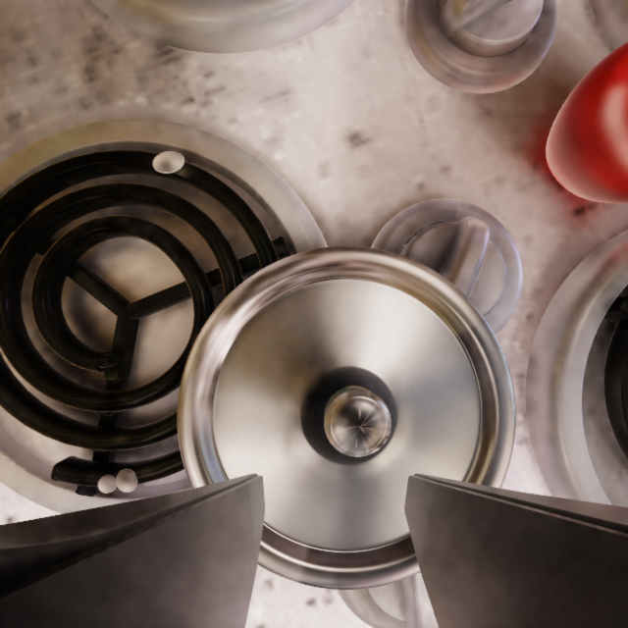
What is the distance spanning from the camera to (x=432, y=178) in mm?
128

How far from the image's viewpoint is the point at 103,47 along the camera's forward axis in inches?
5.07

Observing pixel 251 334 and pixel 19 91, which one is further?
pixel 19 91

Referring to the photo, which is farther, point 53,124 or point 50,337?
point 53,124

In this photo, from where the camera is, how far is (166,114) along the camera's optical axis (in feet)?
0.42

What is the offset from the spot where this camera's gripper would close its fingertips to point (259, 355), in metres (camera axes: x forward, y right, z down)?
(0.019, -0.021, -0.030)

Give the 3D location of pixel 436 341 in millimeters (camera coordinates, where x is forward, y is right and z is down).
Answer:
(105, 36, 8)

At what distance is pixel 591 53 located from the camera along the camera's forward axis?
131mm

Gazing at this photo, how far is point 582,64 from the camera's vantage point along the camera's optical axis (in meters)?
0.13

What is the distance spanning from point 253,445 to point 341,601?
69 millimetres

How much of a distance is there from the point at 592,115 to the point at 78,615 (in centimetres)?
13.7

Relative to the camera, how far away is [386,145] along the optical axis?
128 millimetres

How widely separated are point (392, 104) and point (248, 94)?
5.2cm

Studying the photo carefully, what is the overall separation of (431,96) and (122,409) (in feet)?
0.49

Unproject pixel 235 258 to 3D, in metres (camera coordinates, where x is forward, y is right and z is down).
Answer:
(0.109, -0.024, -0.017)

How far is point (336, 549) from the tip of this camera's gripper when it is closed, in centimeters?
3.1

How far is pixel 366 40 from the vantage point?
0.13 meters

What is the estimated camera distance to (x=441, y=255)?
0.12 metres

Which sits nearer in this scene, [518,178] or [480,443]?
[480,443]

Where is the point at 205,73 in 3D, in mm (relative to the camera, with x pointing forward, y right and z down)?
(129, -39, -87)

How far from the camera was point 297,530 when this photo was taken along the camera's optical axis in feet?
0.34

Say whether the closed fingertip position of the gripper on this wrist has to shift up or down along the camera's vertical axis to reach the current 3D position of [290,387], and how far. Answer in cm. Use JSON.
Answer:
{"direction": "up", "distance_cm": 2.1}

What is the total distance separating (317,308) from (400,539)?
71 millimetres

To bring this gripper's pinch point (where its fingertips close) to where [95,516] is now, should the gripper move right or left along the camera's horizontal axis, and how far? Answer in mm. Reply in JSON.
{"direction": "left", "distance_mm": 25}

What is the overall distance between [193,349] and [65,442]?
0.05 metres
